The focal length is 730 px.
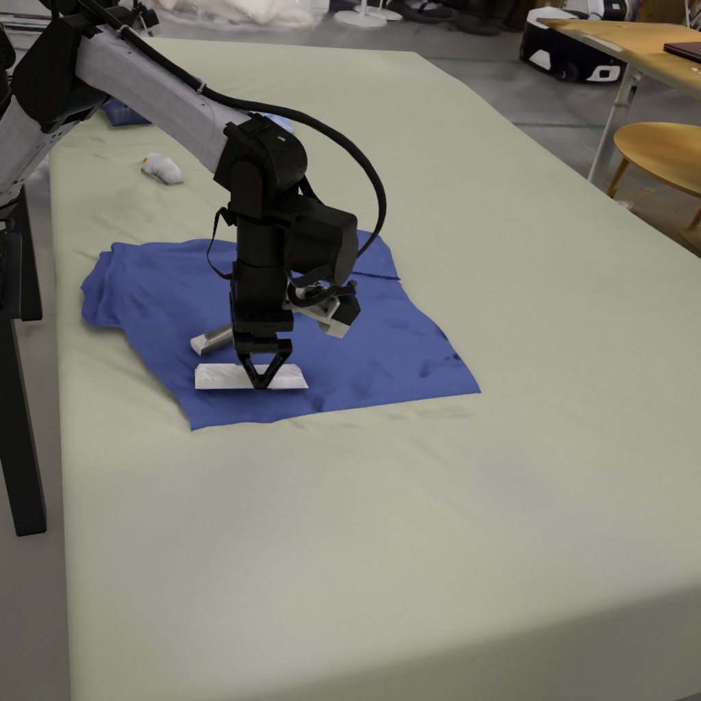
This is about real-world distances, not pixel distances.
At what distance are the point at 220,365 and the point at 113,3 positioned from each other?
98.8 centimetres

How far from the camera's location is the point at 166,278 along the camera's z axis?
3.434 feet

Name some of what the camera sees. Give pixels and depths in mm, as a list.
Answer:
- flat white bar (211, 380): 869 mm
- white packet (161, 169): 1346 mm

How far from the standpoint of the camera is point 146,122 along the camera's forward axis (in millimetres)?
1566

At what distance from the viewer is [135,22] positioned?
1.552 metres

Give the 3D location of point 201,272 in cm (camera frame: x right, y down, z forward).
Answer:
(-21.9, -11.4, 107.0)

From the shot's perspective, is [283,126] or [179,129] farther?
[283,126]

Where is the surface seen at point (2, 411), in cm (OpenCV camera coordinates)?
(-54.9, 9.5, 114.7)

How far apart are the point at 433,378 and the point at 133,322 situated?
0.406 meters

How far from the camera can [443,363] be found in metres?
0.989

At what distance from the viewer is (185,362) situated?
3.004 ft

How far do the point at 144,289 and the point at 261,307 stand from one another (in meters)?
0.299

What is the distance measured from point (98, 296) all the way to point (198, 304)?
13.4 cm

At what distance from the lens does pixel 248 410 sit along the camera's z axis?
86.1cm

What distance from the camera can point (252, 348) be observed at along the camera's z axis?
31.06 inches

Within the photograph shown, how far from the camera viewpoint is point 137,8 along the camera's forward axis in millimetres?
1530

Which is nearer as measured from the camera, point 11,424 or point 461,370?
point 461,370

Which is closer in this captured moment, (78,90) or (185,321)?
(78,90)
